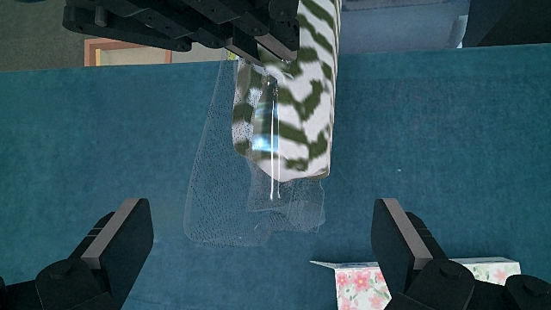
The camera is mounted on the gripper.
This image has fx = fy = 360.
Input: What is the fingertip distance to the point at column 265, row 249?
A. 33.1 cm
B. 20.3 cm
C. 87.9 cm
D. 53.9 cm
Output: A
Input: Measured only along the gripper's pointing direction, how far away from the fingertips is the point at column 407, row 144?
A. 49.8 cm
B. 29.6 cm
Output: B
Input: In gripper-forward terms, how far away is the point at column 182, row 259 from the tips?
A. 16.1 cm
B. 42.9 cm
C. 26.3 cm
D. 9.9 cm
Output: C
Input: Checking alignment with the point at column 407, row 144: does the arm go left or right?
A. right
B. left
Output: A
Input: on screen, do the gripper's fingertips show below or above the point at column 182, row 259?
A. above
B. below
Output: A
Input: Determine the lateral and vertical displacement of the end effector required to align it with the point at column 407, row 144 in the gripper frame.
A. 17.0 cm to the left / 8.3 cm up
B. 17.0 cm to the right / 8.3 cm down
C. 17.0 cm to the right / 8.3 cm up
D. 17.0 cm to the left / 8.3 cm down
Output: B
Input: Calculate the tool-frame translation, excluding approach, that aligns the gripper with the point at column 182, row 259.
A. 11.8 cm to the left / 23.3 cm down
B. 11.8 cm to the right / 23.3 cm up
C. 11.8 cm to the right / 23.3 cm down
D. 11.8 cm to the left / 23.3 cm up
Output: A
